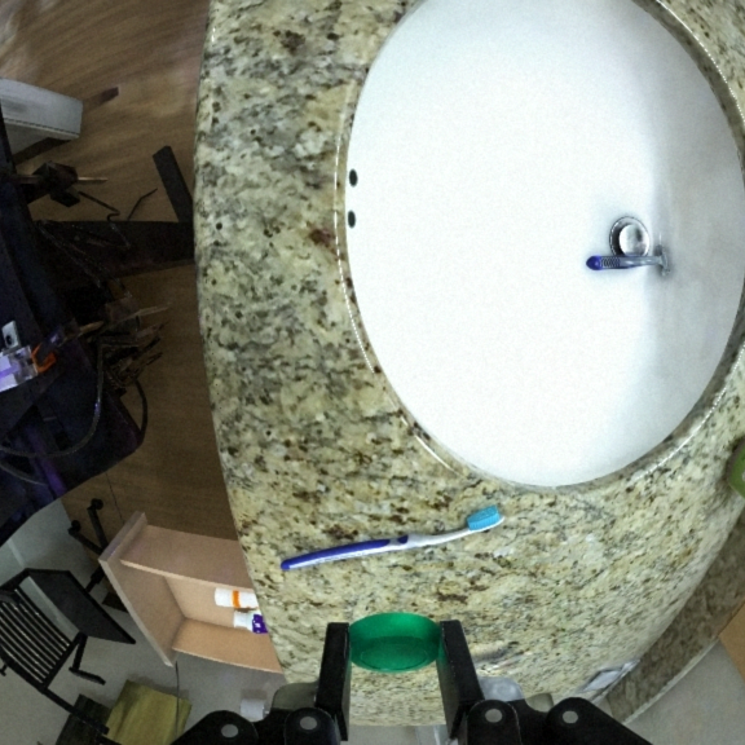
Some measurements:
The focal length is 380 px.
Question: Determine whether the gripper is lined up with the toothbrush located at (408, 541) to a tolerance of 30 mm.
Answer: nope

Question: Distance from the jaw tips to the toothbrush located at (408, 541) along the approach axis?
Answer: 156 mm

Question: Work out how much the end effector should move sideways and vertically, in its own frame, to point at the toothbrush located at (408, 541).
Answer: 19 mm right and 52 mm down

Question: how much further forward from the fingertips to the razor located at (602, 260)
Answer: 241 mm

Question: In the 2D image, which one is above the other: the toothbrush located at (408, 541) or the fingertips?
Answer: the toothbrush located at (408, 541)

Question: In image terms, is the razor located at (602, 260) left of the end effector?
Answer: nope

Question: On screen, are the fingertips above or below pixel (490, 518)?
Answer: below

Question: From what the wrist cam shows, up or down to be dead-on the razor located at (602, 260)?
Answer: up

